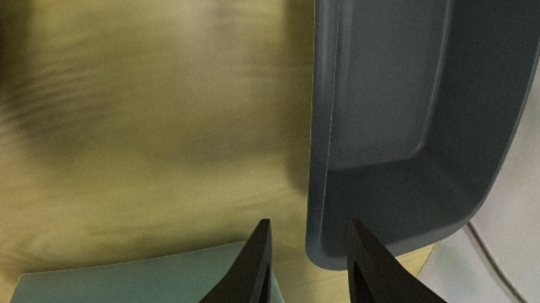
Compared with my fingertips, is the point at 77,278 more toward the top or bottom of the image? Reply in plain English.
The point at 77,278 is closer to the bottom edge than the fingertips.
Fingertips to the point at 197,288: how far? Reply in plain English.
approx 11.2cm
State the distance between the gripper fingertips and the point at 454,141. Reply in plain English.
12.7cm away.
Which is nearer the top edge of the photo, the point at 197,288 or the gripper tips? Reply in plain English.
The gripper tips are closer to the top edge than the point at 197,288.
